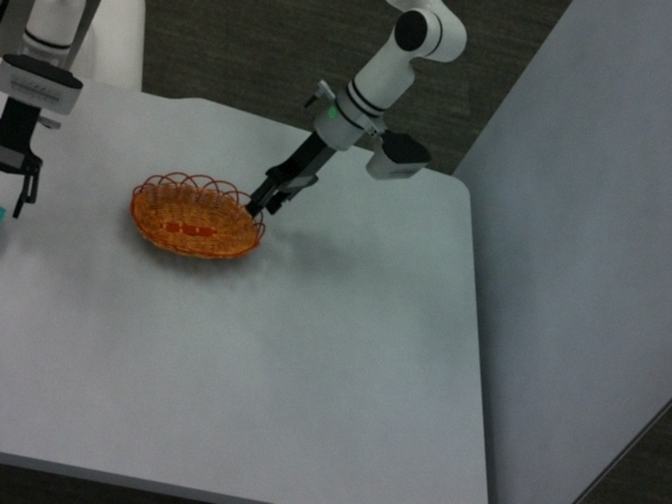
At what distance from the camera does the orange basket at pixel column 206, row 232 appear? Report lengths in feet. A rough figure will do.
9 feet
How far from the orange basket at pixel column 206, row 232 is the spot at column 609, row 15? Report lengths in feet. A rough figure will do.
2 feet
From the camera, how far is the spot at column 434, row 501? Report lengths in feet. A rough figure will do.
9 feet
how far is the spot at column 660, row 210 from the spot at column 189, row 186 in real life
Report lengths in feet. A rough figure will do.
2 feet
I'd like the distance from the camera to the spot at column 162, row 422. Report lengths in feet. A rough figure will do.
9 feet
